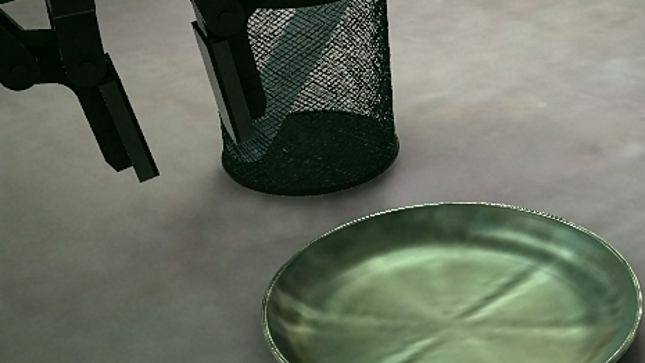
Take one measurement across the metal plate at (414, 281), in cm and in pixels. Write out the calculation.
True span ≈ 14.0 cm
Opposite edges: (260, 312), (643, 312)
Span in pixels = 643 − 260 = 383 px
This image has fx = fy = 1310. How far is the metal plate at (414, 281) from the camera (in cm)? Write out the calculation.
Distance = focal length × true span / span in pixels = 1310 × 14.0 / 383 = 47.9 cm
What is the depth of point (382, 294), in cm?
51.0
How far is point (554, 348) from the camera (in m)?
0.474
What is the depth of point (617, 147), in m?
0.615
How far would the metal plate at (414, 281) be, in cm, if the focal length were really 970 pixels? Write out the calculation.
Distance = focal length × true span / span in pixels = 970 × 14.0 / 383 = 35.5 cm
